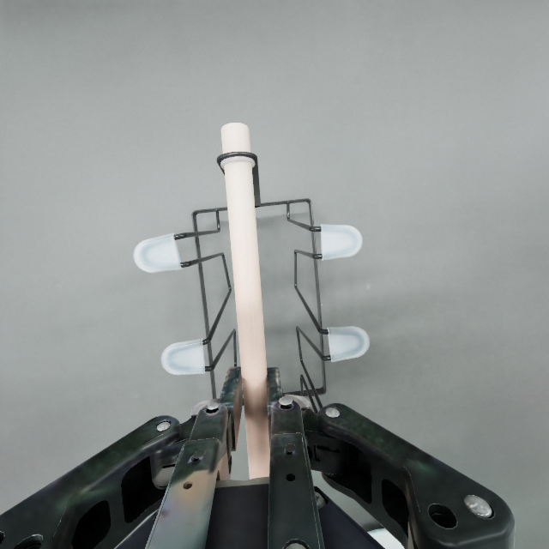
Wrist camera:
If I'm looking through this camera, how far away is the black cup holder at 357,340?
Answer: 163 mm
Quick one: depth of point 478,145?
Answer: 349 mm
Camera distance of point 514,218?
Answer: 361 mm
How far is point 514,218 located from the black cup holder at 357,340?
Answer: 357 mm
